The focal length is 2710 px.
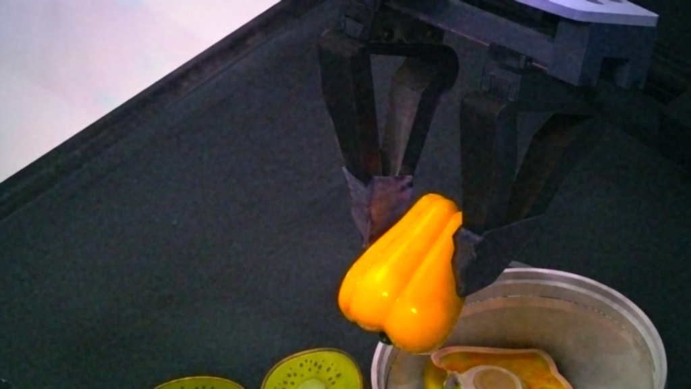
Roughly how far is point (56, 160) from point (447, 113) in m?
0.185

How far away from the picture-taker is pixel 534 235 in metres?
1.207

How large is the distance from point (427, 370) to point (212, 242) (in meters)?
0.155

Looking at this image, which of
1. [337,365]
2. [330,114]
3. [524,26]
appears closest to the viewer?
[524,26]

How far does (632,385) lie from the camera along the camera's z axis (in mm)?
1104

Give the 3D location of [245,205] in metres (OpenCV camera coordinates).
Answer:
(-0.045, 0.005, 1.238)

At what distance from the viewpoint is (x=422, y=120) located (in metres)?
1.024

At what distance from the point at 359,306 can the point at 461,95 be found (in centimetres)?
31.3

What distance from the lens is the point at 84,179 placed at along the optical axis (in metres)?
1.262

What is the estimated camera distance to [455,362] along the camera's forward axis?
1111 millimetres

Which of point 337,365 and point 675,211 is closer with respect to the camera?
point 337,365

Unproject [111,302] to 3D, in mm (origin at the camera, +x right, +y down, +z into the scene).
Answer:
(-103, 47, 1196)

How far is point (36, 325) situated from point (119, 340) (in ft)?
0.131

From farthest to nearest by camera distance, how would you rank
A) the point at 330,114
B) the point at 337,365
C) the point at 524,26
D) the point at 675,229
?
the point at 675,229 > the point at 337,365 > the point at 330,114 > the point at 524,26

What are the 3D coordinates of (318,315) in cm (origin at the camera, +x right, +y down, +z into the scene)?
(-1.2, 5.2, 117.8)

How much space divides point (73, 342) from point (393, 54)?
24.8cm

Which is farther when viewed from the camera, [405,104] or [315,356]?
[315,356]

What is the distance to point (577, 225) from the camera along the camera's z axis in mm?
1209

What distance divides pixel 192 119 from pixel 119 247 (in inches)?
3.68

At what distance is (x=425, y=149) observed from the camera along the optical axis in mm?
1258

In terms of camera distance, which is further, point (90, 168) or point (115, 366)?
point (90, 168)

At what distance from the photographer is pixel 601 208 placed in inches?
47.91

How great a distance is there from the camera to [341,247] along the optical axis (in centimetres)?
121.1
